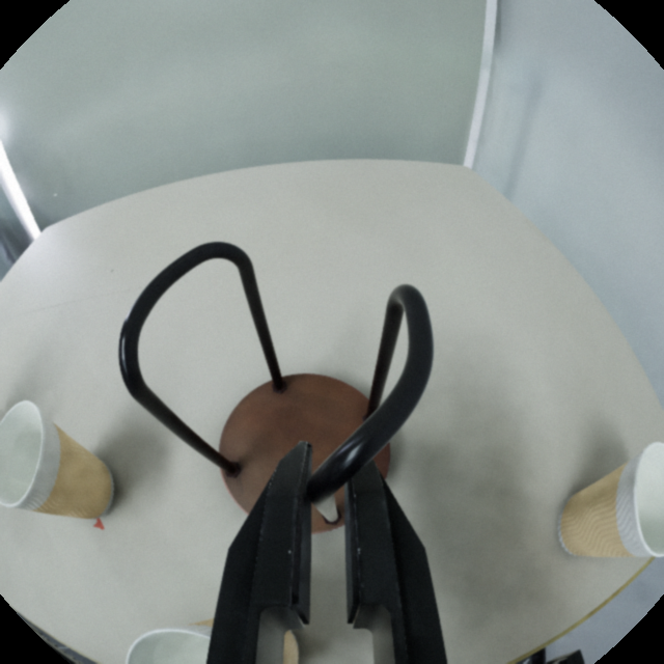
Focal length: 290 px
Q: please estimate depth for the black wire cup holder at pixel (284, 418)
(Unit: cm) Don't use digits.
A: Seventeen centimetres
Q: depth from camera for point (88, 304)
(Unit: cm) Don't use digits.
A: Twenty-nine centimetres
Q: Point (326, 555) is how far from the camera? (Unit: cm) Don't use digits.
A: Fourteen centimetres
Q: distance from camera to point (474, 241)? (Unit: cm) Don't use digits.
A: Thirty-five centimetres
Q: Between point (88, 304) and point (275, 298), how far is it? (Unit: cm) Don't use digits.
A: Twenty-six centimetres
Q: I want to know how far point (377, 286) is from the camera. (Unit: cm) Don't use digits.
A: Twenty-nine centimetres
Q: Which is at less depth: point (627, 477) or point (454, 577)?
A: Point (627, 477)
